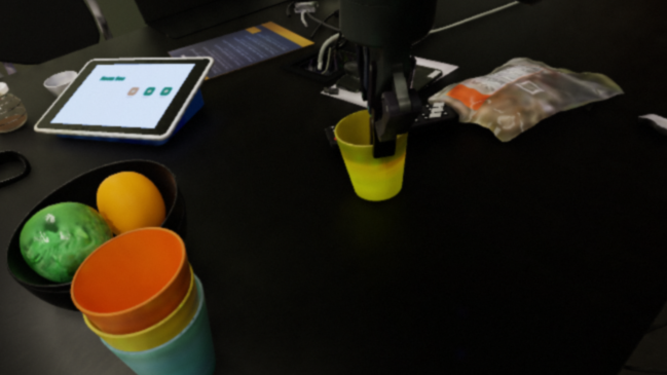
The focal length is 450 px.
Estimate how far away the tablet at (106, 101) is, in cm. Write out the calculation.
True span ≈ 25.8 cm
Endpoints: (53, 103), (203, 100)
Span in the image = √((203 - 53)² + (103 - 100)²) = 150 px
Depth = focal length · true span / span in the image = 450 · 25.8 / 150 = 77.4 cm
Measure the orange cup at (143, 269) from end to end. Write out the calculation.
True span ≈ 7.7 cm
Endpoints: (92, 321), (178, 235)
Span in the image = √((178 - 92)² + (321 - 235)²) = 122 px
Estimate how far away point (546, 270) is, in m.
0.41
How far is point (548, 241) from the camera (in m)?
0.43
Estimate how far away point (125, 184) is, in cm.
43.7
